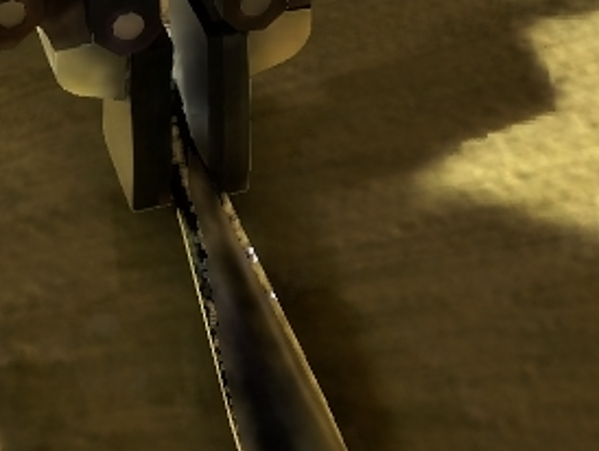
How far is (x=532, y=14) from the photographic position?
393mm

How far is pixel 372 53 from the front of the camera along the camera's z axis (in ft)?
1.260

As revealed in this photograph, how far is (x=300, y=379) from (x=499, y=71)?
0.095 m

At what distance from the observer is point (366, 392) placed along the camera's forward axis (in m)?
0.324

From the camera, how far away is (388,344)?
1.086 ft

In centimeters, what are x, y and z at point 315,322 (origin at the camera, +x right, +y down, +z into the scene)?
(0.3, 1.6, 33.4)

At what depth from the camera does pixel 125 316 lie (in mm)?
335

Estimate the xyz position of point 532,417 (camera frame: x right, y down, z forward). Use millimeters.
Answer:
(38, 31, 320)

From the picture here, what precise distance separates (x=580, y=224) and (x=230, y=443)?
0.079 meters

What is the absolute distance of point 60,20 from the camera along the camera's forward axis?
0.312 metres

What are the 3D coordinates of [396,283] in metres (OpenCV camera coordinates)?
(0.017, 0.010, 0.341)

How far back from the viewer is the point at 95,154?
0.363 meters

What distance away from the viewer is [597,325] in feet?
1.099

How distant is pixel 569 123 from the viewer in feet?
1.216
